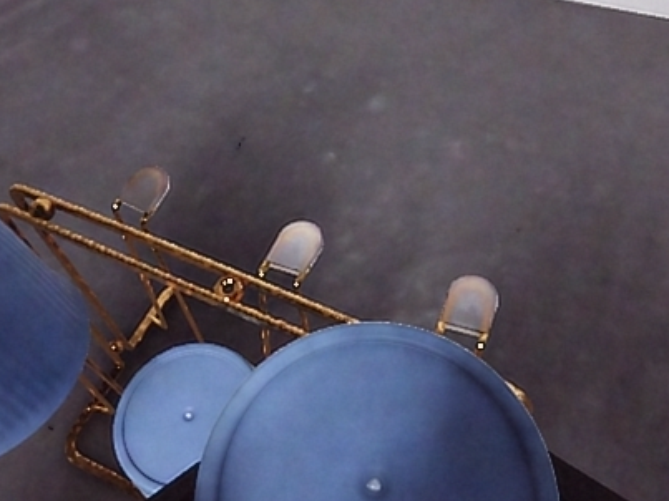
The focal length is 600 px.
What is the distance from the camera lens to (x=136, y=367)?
39.9 centimetres

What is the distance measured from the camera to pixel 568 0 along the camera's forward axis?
574 mm

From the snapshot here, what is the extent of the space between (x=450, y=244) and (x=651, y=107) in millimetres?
226

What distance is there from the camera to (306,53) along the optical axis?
1.825ft

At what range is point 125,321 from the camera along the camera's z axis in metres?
0.417

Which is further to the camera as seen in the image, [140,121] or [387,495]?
[140,121]

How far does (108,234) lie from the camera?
0.457 metres

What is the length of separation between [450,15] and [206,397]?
0.475 meters

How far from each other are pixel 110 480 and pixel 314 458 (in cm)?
30.5

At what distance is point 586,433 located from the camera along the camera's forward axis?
36.1cm

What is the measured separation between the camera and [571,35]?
21.58 inches

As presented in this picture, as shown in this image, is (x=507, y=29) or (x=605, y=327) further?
(x=507, y=29)

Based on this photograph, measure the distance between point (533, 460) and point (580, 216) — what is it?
1.256 feet

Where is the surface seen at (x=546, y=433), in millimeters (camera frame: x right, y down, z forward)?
(127, 108, 362)

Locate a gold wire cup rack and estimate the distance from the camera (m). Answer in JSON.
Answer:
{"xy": [148, 196], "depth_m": 0.289}

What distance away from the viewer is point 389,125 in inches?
19.77

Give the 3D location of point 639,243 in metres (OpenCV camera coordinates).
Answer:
(0.220, -0.007, 0.428)
